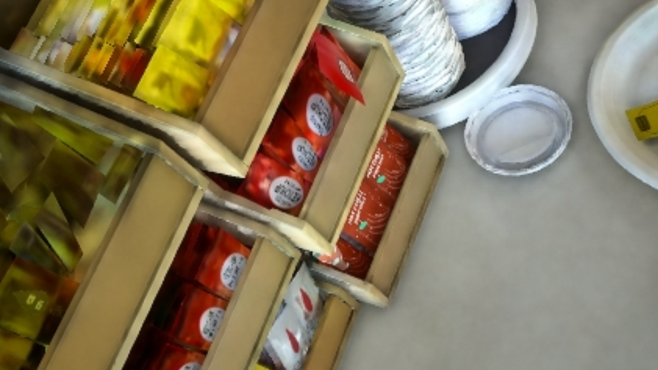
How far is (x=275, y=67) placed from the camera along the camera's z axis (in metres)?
0.405

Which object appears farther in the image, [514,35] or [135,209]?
[514,35]

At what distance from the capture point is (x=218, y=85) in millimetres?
371

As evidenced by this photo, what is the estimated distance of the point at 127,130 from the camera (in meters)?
0.364

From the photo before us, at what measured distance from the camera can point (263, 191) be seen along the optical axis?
1.479ft

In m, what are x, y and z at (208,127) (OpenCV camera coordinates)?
(-0.067, -0.032, 0.367)

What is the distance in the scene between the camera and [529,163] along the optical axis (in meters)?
0.608

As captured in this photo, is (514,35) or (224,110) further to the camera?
(514,35)

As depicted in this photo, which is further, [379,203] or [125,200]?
[379,203]

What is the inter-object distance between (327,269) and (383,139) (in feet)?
0.435

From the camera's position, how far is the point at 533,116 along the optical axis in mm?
628

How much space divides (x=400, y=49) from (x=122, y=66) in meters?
0.290

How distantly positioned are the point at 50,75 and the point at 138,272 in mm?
121

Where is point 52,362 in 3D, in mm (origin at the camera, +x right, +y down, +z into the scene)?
(-141, 91, 329)

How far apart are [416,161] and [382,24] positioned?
0.127 metres

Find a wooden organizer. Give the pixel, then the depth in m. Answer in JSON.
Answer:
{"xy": [253, 320], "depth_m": 0.475}

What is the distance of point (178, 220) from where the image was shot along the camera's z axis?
389mm

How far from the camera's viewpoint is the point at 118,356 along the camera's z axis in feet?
1.189
